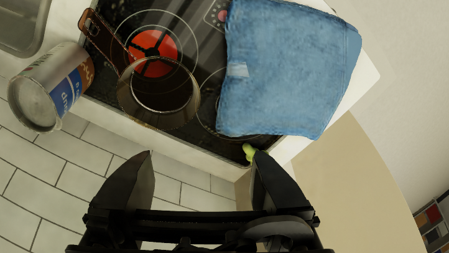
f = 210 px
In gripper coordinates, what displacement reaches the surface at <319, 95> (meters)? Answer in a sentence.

Shift 0.130 m to the right, 0.018 m up and 0.119 m forward.

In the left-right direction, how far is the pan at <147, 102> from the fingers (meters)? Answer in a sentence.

The left/right displacement of the pan at <147, 102> relative to the tool tip is 0.067 m to the left.

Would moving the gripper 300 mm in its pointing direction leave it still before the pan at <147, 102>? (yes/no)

No

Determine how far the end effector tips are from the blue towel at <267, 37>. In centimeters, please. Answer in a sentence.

The separation between the fingertips and the blue towel at <267, 37> measures 13.5 cm.

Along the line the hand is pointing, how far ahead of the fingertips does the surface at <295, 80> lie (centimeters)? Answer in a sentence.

In the gripper's forward direction, the gap from the tips to the surface at <295, 80> measures 11.2 cm.

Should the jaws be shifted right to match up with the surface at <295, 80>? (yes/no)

Yes

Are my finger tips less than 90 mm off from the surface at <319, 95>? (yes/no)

No

